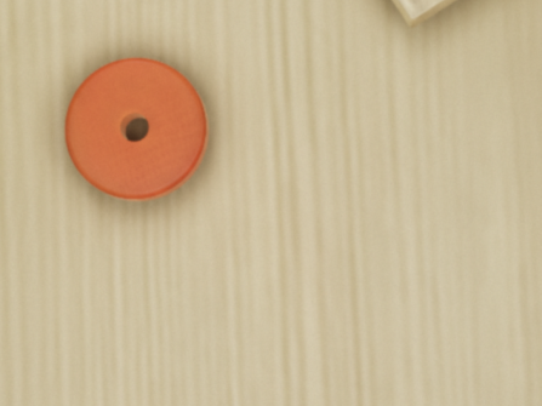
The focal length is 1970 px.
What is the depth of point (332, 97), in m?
0.522
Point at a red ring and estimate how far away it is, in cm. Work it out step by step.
Location: (110, 107)
Edges: (64, 129), (208, 129)
Apparent size = 208 - 64 = 144 px
Real size ≈ 3.8 cm
Depth = focal length × real size / apparent size = 1970 × 3.8 / 144 = 52.0 cm
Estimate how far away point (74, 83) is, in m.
0.526
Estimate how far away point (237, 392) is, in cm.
51.2
